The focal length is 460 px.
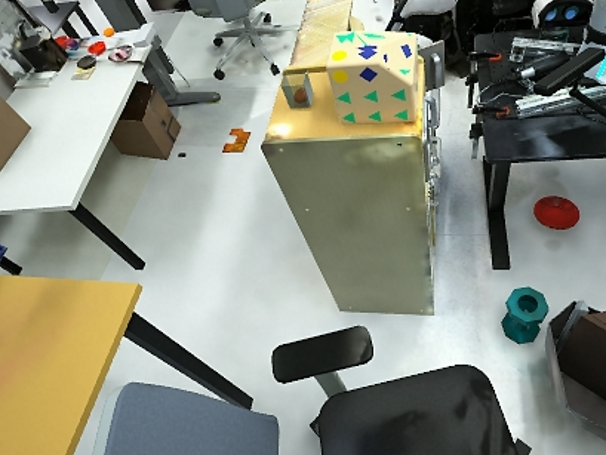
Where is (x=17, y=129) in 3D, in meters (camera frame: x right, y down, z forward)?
(-1.267, -0.440, 2.119)

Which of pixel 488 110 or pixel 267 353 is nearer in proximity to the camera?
pixel 488 110

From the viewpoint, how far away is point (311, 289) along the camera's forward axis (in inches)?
79.65

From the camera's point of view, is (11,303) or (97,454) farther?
(11,303)

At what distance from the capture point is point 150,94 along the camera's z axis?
2669mm

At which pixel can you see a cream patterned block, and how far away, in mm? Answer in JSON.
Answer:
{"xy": [356, 79], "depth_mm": 964}

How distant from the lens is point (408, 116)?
40.45 inches

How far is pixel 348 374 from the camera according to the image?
5.860 ft

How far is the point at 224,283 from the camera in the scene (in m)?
2.158

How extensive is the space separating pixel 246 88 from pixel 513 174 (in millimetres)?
1706

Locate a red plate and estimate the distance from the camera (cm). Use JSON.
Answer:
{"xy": [556, 215], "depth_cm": 187.9}

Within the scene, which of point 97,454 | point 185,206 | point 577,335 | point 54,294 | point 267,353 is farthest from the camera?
point 185,206

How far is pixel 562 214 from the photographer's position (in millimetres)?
1878

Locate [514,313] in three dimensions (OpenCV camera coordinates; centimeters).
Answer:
(71.7, 28.8, 153.1)

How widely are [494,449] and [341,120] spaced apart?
86.7 centimetres

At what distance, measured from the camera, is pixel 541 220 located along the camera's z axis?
1.861 meters

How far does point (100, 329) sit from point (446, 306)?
50.37 inches

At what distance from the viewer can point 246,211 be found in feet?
7.749

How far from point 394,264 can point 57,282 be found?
960mm
